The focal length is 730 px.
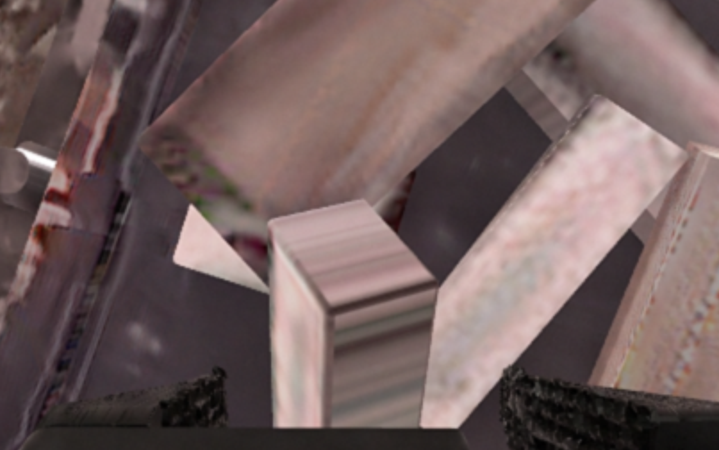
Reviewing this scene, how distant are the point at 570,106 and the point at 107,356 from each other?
181 millimetres

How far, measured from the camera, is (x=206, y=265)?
0.237m

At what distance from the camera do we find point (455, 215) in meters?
0.264

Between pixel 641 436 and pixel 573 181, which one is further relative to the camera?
pixel 573 181

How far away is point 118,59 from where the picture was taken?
0.257 metres

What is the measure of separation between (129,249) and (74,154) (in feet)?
0.129

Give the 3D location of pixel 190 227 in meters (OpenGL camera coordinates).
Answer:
(-0.056, -0.001, -0.237)

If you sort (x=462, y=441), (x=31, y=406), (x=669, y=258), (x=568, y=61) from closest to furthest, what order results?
(x=462, y=441)
(x=669, y=258)
(x=568, y=61)
(x=31, y=406)

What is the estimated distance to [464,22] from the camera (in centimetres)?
20.9

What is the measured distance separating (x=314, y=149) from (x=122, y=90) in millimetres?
89

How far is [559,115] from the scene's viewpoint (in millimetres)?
238

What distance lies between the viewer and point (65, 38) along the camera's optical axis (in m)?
0.340

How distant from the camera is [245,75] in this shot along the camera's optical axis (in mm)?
211

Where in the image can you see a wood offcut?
(364,284)

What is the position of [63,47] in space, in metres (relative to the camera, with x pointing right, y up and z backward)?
(-0.142, 0.085, -0.340)

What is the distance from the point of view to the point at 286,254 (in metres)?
0.185

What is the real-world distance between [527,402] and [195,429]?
0.095m
